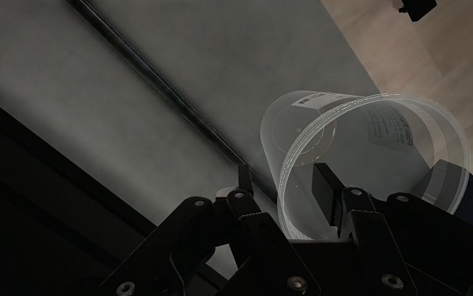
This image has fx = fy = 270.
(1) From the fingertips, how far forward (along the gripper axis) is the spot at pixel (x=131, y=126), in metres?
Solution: 0.101
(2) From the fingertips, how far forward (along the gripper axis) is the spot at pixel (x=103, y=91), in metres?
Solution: 0.099
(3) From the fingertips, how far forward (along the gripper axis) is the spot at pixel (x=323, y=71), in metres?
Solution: 0.122
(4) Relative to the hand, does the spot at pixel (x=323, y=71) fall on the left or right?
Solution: right
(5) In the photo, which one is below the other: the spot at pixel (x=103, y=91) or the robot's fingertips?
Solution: the robot's fingertips
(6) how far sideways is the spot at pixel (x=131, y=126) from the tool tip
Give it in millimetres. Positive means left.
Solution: 131
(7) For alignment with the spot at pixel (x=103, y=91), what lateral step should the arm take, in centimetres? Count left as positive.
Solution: 15.2
